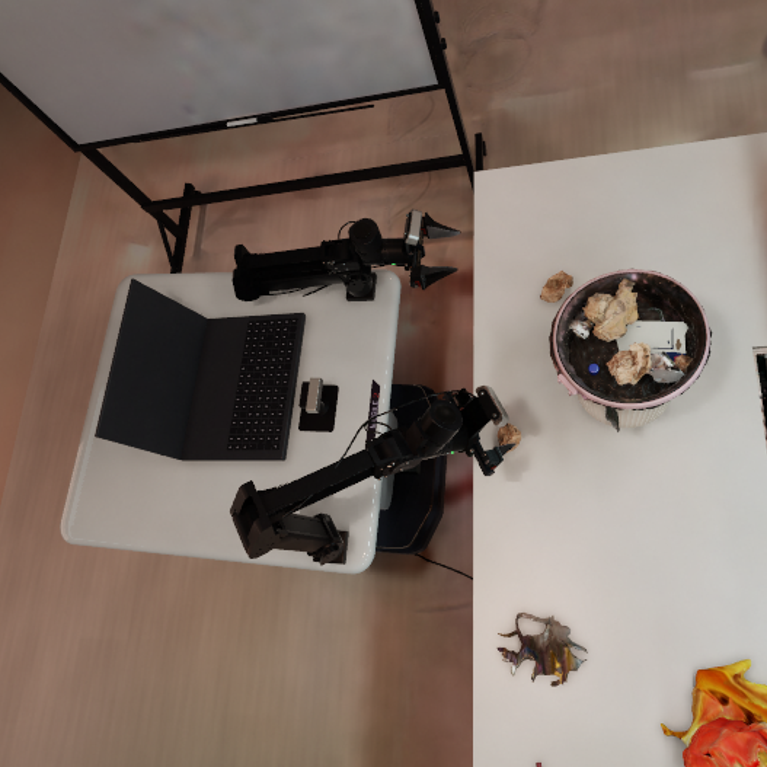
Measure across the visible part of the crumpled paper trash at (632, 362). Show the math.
Physical size ≈ 7.5 cm
Edges: (615, 377), (650, 347)
Apparent size = √((650 − 615)² + (377 − 347)²) = 46 px
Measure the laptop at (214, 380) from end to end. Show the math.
Physical size ≈ 39.4 cm
Edges: (112, 360), (293, 397)
Apparent size = √((293 − 112)² + (397 − 360)²) = 185 px
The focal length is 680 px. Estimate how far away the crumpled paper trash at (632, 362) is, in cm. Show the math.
Distance = focal length × physical size ÷ apparent size = 680 × 7.5 ÷ 46 = 110.9 cm
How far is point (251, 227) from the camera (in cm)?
273.4
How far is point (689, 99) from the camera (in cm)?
238.1
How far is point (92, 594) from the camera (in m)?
2.388
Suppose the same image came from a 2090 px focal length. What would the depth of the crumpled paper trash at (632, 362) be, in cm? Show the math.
Distance = focal length × physical size ÷ apparent size = 2090 × 7.5 ÷ 46 = 340.8 cm
